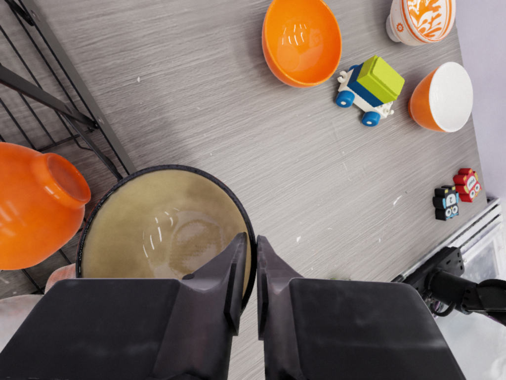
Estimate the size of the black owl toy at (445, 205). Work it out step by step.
True size ≈ 7.8 cm
Opposite edges: (445, 185), (445, 221)
Apparent size = 221 − 185 = 36 px
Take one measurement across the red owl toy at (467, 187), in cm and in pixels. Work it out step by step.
True size ≈ 7.9 cm
Opposite edges: (461, 168), (472, 201)
Apparent size = √((472 − 461)² + (201 − 168)²) = 35 px
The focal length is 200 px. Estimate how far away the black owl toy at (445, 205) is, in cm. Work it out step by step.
Depth = focal length × true size ÷ apparent size = 200 × 7.8 ÷ 36 = 43.3 cm
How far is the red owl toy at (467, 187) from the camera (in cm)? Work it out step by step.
Depth = focal length × true size ÷ apparent size = 200 × 7.9 ÷ 35 = 45.1 cm
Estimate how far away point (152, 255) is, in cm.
18.3
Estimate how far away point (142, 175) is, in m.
0.14
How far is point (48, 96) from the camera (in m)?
0.13
